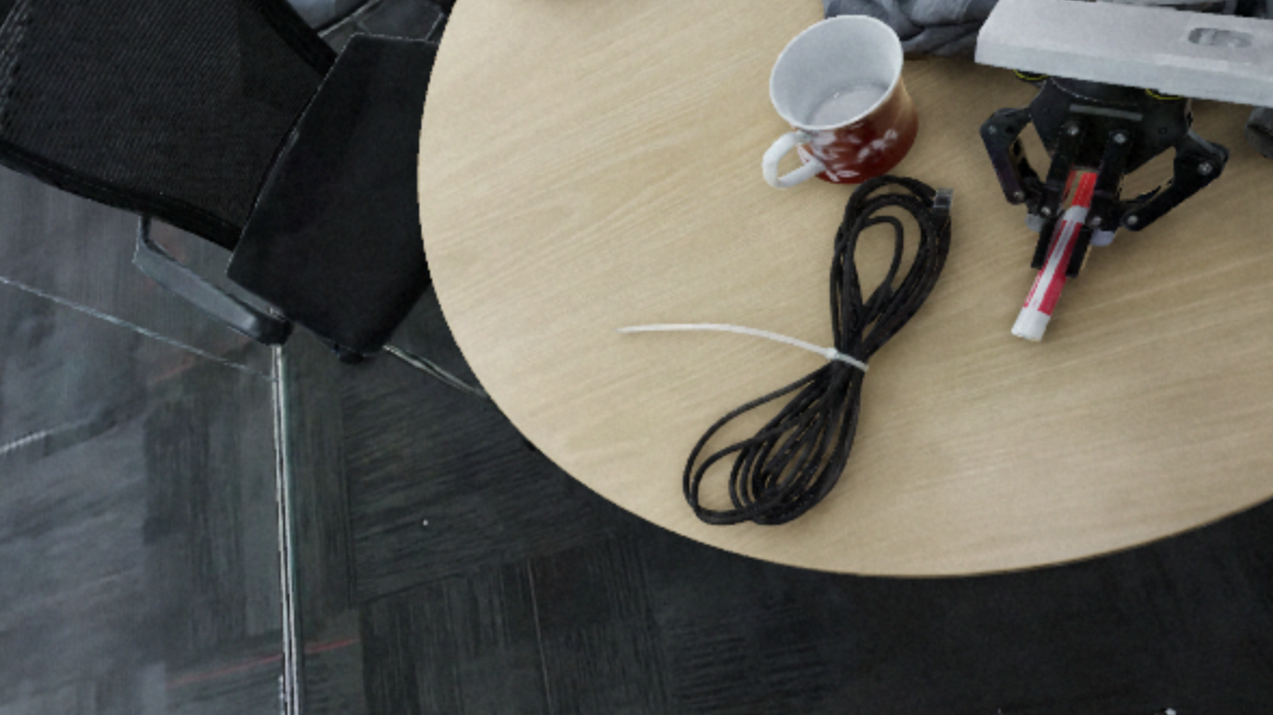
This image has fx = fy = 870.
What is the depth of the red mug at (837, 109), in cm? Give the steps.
Physical span ~ 12.5 cm
Edge pixels: (830, 17), (843, 183)
Span in the image = sqrt((843 - 830)**2 + (183 - 17)**2) = 167 px
Depth = focal length * physical span / span in the image = 870 * 12.5 / 167 = 65.1 cm
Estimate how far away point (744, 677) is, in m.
1.342
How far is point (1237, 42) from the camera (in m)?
0.408
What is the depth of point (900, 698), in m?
1.232
